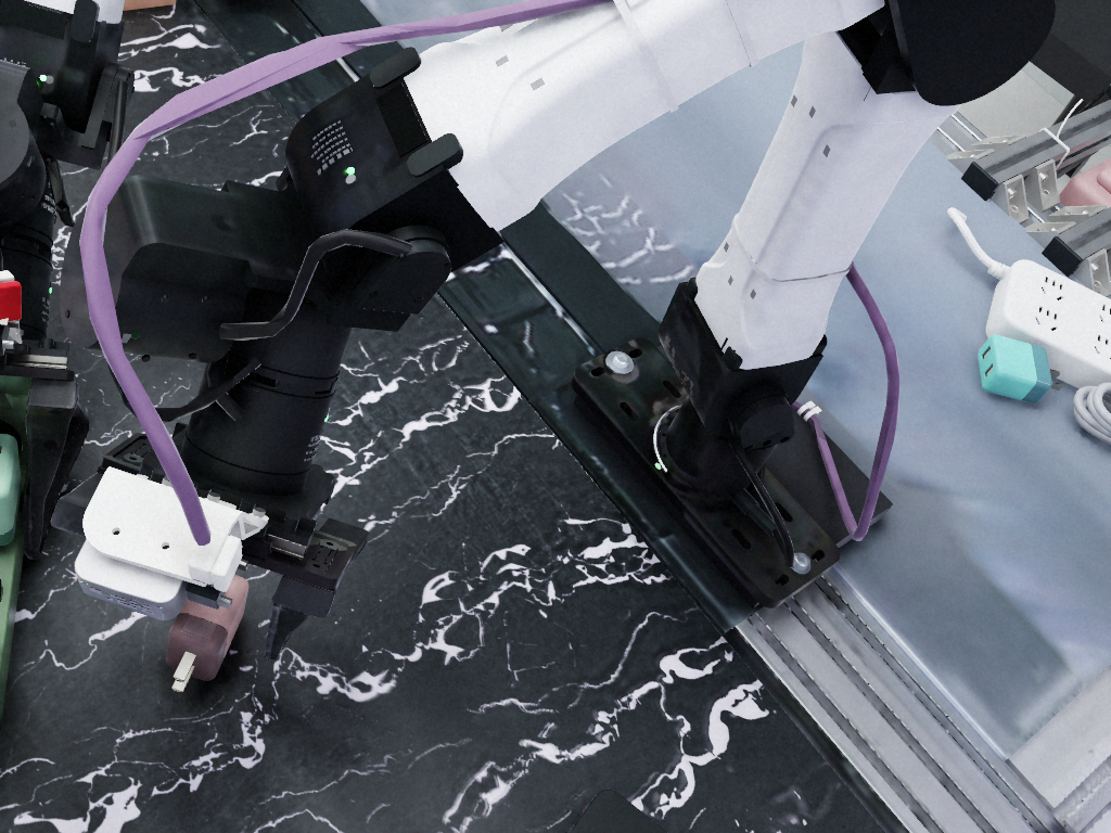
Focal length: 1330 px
Along the viewing direction, how far away is the teal charger @ 1000,359, in mm?
Answer:
989
check: width of the teal charger @ 1000,359 < 36 millimeters?
Answer:
No.
